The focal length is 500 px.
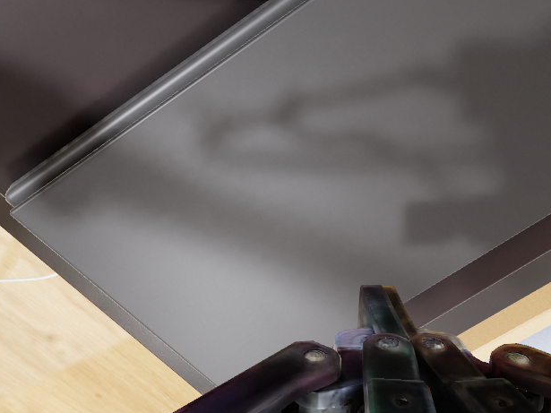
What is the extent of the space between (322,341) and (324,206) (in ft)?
0.381

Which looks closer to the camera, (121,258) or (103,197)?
(103,197)

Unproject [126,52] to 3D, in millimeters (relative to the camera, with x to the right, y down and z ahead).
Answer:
(-81, -84, 272)

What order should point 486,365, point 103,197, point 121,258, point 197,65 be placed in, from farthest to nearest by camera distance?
point 121,258 → point 103,197 → point 197,65 → point 486,365

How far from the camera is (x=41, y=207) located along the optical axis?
0.282m

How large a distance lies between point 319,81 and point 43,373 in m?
1.474

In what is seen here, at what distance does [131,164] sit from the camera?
0.912ft

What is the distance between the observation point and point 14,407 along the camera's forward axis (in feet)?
4.930

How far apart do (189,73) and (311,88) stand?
0.217 feet

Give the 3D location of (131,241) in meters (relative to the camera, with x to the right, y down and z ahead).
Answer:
(-0.086, 0.021, 0.302)

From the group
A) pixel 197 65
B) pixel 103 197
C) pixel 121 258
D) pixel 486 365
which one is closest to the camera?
pixel 486 365

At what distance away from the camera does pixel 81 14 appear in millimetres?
259

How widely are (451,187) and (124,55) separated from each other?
214mm

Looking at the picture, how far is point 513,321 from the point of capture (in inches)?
34.40

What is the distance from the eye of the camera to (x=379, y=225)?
1.071 feet

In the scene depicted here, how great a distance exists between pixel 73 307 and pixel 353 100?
4.175 ft

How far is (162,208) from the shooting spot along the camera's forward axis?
0.294 meters

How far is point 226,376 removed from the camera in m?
0.371

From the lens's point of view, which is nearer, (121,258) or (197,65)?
(197,65)

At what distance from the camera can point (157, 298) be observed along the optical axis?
0.326 meters

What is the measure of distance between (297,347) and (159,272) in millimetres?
215

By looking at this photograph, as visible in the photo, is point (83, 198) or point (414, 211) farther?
point (414, 211)

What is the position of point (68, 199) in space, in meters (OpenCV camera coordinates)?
(-0.115, -0.004, 0.282)
